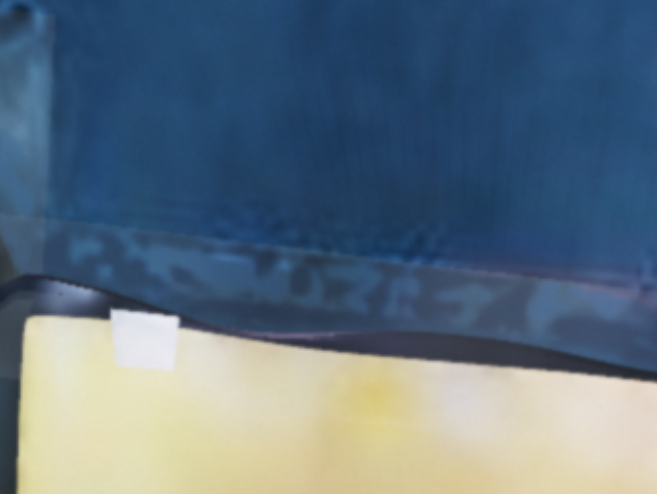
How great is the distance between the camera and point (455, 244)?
0.176 metres

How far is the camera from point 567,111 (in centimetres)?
16.8

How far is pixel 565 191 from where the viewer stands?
170 mm

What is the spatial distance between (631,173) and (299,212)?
0.094 meters

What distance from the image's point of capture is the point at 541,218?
17.2 centimetres

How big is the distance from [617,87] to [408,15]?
2.38 inches

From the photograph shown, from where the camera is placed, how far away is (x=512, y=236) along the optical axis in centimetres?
17.3

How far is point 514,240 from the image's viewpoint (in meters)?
0.173

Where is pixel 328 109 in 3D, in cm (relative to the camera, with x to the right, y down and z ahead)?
(0.1, -3.8, 17.9)

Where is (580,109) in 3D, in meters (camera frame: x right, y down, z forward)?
(0.070, -0.038, 0.168)

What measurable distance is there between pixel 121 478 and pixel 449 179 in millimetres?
133

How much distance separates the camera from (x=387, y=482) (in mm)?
180

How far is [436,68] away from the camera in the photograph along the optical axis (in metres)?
0.174

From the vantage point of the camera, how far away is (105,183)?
0.191 m

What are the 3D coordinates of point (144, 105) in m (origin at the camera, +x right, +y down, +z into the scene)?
(-0.050, -0.039, 0.188)
